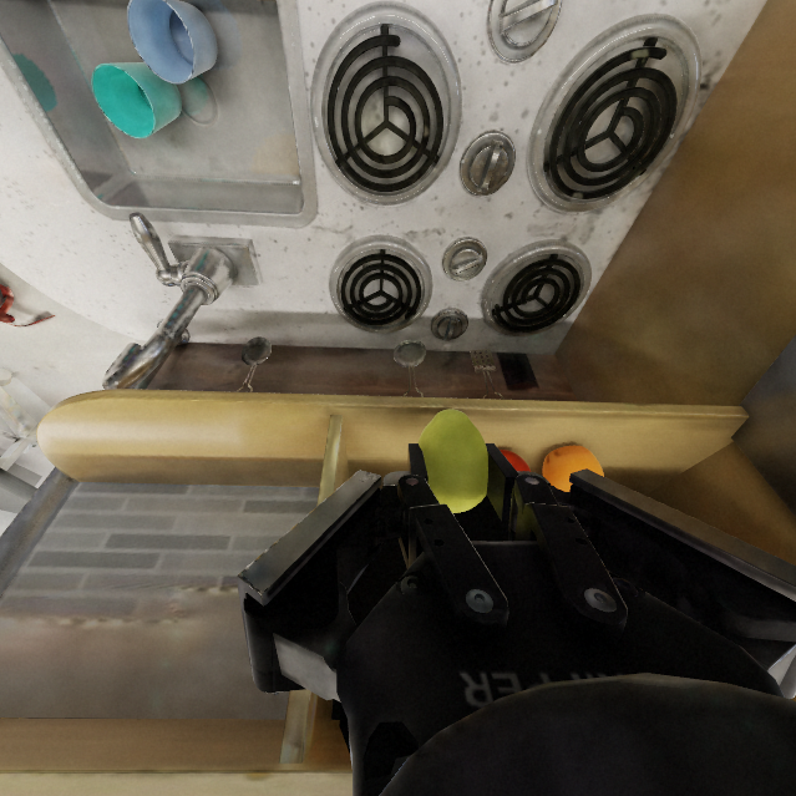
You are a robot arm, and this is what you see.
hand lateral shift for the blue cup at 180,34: 0.23 m to the left.
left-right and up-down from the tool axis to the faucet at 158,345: 0.24 m to the left and 0.04 m up.
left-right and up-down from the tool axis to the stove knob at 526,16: 0.07 m to the right and 0.28 m up.
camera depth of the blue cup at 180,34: 0.29 m.
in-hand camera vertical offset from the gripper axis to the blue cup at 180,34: 0.32 m up.
